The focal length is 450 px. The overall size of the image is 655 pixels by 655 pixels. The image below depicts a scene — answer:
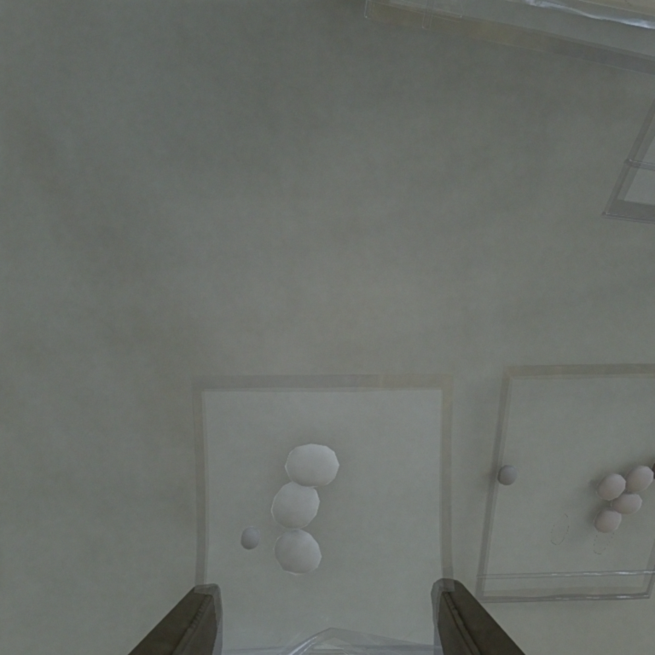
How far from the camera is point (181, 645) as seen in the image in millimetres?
67

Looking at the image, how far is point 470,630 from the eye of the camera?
0.071 m

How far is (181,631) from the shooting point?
2.80 inches

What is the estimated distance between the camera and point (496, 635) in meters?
0.069

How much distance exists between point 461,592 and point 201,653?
4.7cm

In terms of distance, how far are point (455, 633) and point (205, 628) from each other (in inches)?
1.66

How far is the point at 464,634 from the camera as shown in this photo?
7.0cm

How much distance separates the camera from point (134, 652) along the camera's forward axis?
0.066 metres

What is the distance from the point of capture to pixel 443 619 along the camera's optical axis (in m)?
0.081

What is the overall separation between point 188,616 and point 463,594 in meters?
0.049

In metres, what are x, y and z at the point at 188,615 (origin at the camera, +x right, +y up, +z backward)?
(-0.024, -0.049, -0.076)

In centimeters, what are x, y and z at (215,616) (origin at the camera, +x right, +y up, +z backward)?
(-2.1, -5.4, -8.4)

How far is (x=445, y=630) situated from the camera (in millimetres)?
79
